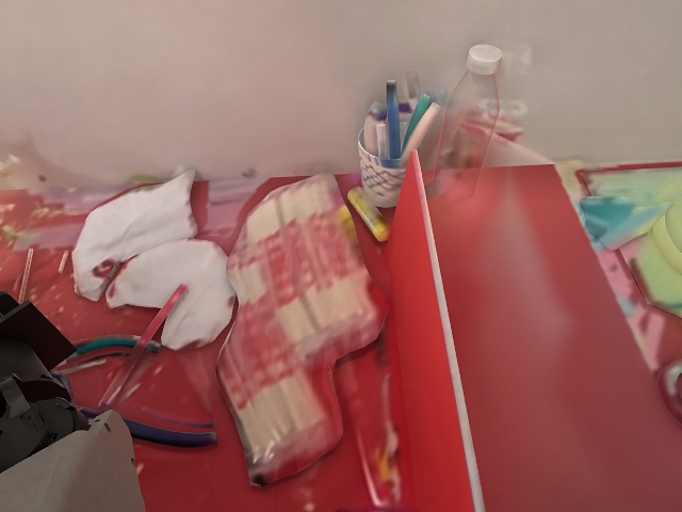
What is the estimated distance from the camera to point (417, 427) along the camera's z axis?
424 mm

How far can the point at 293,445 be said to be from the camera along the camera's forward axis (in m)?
0.431

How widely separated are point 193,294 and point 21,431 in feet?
0.858

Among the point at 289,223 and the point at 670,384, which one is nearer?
the point at 670,384

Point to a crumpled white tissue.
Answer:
(96, 246)

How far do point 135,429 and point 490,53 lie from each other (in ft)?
1.654

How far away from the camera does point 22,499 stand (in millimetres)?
204

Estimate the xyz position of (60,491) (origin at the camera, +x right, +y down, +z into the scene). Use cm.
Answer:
(-12.0, 10.1, 20.5)

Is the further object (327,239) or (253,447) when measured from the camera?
(327,239)

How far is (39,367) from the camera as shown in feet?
1.166

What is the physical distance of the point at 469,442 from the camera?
318 mm

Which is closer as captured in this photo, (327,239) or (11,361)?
(11,361)

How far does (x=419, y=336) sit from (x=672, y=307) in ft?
1.024

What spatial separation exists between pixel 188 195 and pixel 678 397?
0.585 m

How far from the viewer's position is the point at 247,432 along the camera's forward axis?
439mm

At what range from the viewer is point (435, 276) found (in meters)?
0.402

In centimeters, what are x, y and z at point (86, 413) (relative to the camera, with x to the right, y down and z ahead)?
(-23.5, 14.6, 44.4)

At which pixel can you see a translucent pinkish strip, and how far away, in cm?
(118,378), 48.0 cm

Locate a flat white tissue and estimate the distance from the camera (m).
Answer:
(198,309), 0.525 m

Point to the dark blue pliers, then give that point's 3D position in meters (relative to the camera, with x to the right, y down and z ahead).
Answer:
(136,427), at (-0.188, 0.158, 0.441)

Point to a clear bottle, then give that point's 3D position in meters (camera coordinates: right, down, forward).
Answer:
(476,116), at (0.148, -0.152, 0.522)

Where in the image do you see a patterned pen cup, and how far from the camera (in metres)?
(385, 182), 0.585 metres

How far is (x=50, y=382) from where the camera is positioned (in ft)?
1.112
